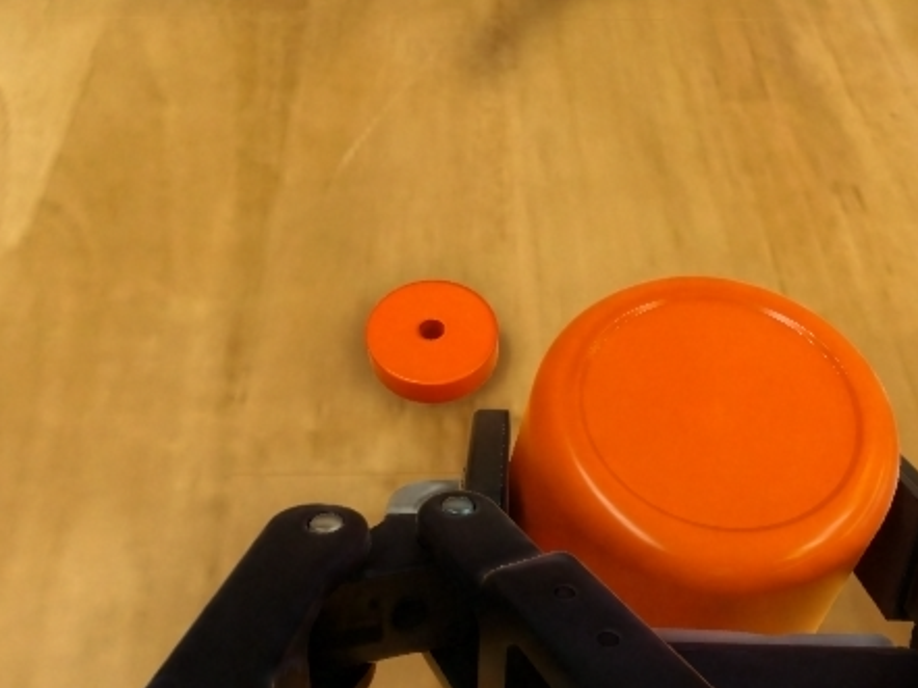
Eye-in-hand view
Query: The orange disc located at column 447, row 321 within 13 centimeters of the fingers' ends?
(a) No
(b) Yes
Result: (b)
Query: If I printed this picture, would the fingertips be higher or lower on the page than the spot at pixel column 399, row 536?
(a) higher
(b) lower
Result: (a)
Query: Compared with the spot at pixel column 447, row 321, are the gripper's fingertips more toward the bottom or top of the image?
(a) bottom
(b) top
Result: (a)
